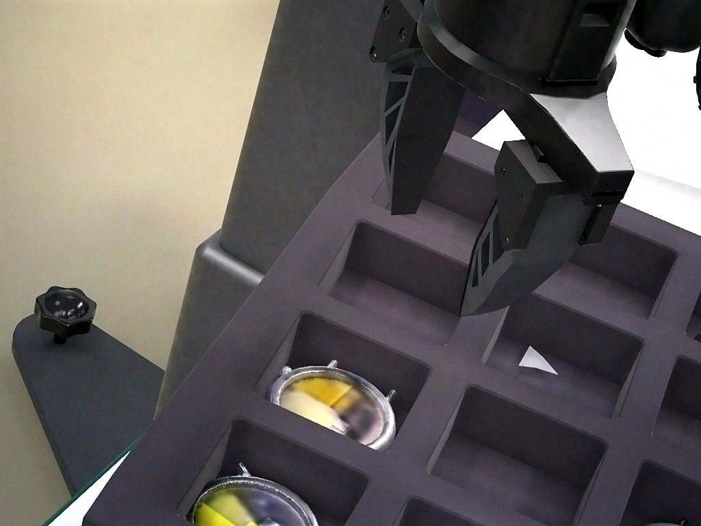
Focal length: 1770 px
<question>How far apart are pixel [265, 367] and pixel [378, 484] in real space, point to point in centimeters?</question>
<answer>My estimate is 7.3 cm.</answer>
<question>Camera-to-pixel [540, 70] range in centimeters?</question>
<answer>Around 61.5 cm.</answer>
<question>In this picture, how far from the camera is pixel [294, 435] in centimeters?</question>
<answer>Roughly 68.6 cm from the viewpoint.</answer>
